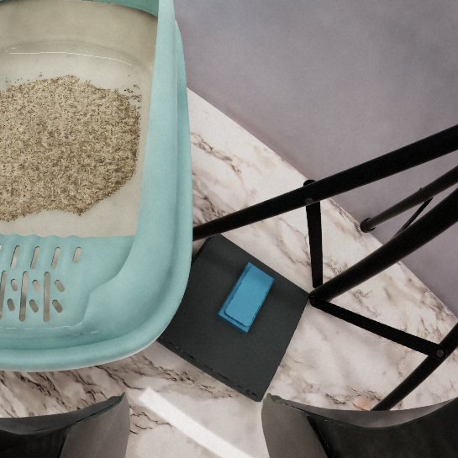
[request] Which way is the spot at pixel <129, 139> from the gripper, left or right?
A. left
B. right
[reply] A.
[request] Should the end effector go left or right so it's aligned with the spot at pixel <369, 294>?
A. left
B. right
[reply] B.
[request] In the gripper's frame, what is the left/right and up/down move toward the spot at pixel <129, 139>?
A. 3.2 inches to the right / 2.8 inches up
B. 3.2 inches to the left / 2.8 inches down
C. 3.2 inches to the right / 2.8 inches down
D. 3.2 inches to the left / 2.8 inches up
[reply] D.
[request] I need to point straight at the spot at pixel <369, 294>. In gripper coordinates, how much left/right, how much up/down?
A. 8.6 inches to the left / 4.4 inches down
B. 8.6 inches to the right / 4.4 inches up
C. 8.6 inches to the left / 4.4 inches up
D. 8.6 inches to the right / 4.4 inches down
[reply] D.
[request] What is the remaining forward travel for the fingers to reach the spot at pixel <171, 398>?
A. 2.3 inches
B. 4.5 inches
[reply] B.
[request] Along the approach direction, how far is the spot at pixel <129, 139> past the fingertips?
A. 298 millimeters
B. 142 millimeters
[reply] A.
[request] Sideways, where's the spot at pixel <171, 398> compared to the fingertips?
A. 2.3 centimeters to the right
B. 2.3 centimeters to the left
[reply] B.
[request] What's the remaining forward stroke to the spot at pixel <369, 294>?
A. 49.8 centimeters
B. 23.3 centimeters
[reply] B.
